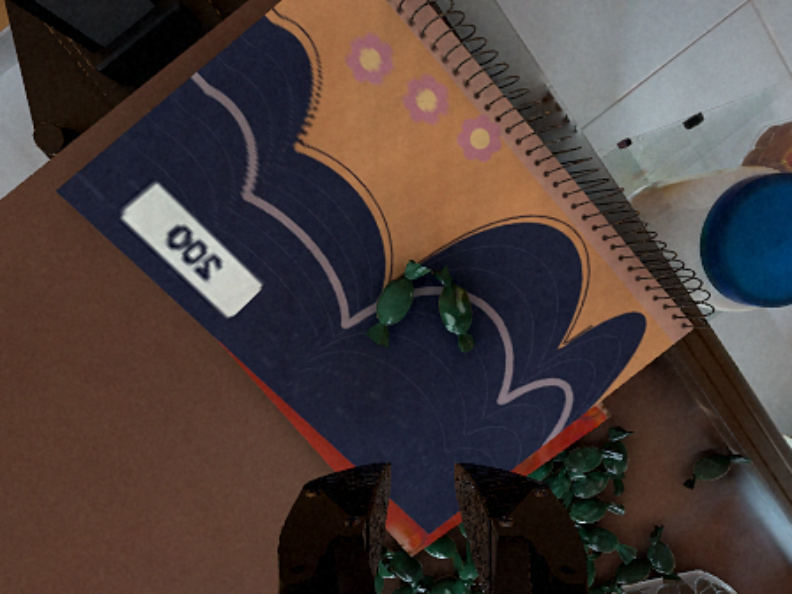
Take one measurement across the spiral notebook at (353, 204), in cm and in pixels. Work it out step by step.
Physical size ≈ 27.4 cm
Edge pixels: (217, 53), (559, 432)
Apparent size = √((559 - 217)² + (432 - 53)²) = 510 px
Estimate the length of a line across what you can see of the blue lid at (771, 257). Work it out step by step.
Physical size ≈ 11.6 cm
Edge pixels: (771, 173), (771, 307)
Apparent size = 307 - 173 = 134 px
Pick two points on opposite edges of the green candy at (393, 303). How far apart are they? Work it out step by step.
Physical size ≈ 4.6 cm
Edge pixels: (374, 341), (415, 262)
Apparent size = √((415 - 374)² + (341 - 262)²) = 89 px
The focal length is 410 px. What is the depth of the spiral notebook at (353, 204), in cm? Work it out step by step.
Depth = focal length · physical size / apparent size = 410 · 27.4 / 510 = 22.0 cm
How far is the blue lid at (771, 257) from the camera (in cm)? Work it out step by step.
Depth = focal length · physical size / apparent size = 410 · 11.6 / 134 = 35.5 cm
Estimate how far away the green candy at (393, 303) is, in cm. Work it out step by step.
Depth = focal length · physical size / apparent size = 410 · 4.6 / 89 = 21.2 cm
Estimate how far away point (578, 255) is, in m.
0.229
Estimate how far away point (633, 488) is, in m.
0.302
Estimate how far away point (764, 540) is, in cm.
31.8
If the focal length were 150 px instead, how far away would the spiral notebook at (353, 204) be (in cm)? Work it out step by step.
Depth = focal length · physical size / apparent size = 150 · 27.4 / 510 = 8.1 cm
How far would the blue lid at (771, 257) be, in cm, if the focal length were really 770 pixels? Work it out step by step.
Depth = focal length · physical size / apparent size = 770 · 11.6 / 134 = 66.7 cm
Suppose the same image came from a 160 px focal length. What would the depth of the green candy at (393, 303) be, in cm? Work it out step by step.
Depth = focal length · physical size / apparent size = 160 · 4.6 / 89 = 8.3 cm
